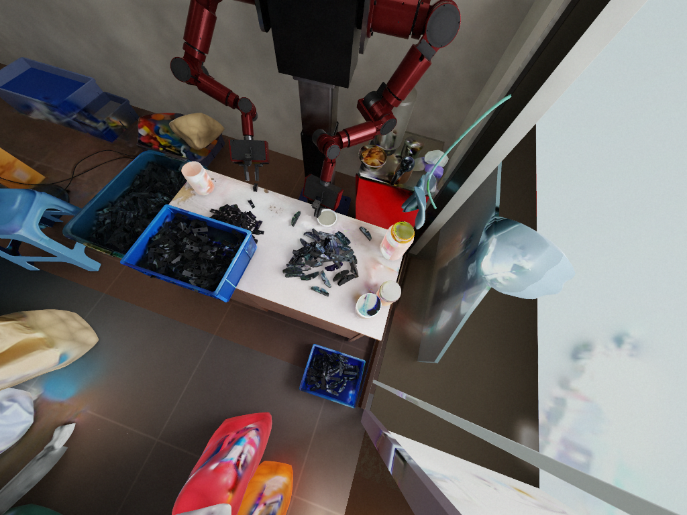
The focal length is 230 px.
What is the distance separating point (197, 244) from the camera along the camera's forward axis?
0.84 metres

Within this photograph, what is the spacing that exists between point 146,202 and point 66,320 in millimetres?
962

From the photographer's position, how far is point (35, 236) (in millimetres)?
1290

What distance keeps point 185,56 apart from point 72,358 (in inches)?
64.99

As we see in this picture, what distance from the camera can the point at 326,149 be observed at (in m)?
0.80

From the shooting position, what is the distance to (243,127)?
0.94 meters

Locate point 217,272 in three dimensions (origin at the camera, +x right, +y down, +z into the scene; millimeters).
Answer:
(-425, 51, 785)

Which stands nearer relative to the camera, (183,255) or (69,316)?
(183,255)

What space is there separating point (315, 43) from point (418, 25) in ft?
1.11

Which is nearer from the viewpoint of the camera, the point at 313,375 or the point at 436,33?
the point at 436,33

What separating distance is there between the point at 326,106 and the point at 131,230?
3.299 ft

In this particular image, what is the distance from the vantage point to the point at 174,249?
83.4cm

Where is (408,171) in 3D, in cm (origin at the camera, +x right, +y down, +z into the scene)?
(31.3, -41.6, 112.7)

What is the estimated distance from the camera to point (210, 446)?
38.92 inches

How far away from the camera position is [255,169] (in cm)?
99.5

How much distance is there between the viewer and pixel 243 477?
824 millimetres

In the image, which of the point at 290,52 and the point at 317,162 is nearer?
the point at 290,52
